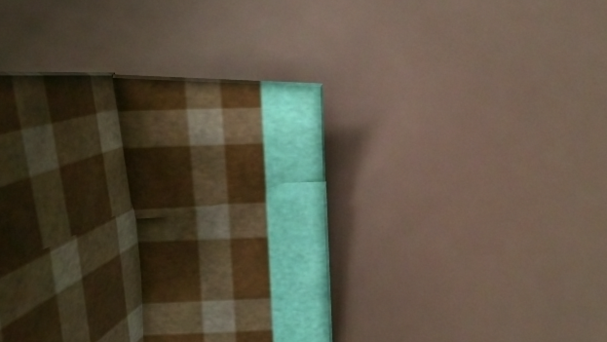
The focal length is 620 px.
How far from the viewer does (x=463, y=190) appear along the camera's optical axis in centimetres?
26.6

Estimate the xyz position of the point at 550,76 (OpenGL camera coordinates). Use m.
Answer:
(0.110, 0.042, -0.265)

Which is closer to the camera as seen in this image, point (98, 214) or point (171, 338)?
point (98, 214)

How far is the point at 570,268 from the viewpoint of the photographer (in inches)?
9.83

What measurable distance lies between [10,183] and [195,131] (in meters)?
0.077

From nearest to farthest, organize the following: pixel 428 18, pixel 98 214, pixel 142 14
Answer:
pixel 98 214
pixel 428 18
pixel 142 14

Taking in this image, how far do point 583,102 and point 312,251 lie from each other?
13.4 cm

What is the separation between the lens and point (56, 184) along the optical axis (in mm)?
212

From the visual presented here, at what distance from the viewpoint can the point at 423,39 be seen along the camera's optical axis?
0.926ft

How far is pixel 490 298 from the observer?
0.838 ft

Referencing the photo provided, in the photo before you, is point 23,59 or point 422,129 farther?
point 23,59

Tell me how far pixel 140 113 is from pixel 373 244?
11.0 cm

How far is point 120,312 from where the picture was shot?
0.249 m

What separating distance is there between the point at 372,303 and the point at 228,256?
0.065 meters

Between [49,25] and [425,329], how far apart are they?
23.7cm

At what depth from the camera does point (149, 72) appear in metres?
0.312

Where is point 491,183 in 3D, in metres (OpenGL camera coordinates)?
(0.082, -0.005, -0.264)

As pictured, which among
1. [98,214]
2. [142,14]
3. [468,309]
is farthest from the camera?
[142,14]

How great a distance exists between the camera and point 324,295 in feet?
0.852

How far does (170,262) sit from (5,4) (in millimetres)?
172

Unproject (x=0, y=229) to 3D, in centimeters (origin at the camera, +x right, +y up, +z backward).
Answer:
(-8.6, -1.7, -18.7)

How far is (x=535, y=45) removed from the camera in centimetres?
26.9
